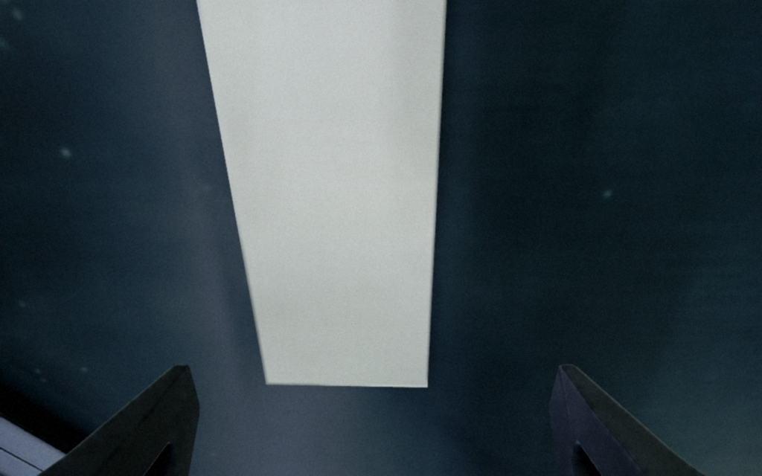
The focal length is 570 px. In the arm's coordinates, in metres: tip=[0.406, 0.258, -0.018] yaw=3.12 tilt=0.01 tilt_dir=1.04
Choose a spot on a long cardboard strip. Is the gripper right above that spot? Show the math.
Long cardboard strip: at (350, 120)
Going straight down, the gripper lands at: (376, 263)
Offset right in the picture ≈ -0.006 m
Offset up in the picture ≈ 0.041 m
Picture right, in the arm's axes = (cos(yaw), sin(yaw)) = (cos(3.12), sin(3.12)) = (-1.000, 0.022)
Picture up, in the arm's axes = (-sin(yaw), cos(yaw)) = (-0.022, -1.000)
Move = offset right × picture right + offset up × picture up = -0.006 × (-1.000, 0.022) + 0.041 × (-0.022, -1.000) = (0.005, -0.041) m
New position = tip + move = (0.406, 0.258) + (0.005, -0.041) = (0.411, 0.217) m
Distance to move = √(0.005² + (-0.041)²) = 0.041 m
Lined up (within 0.02 m)? 0.041 ≥ 0.02, so no
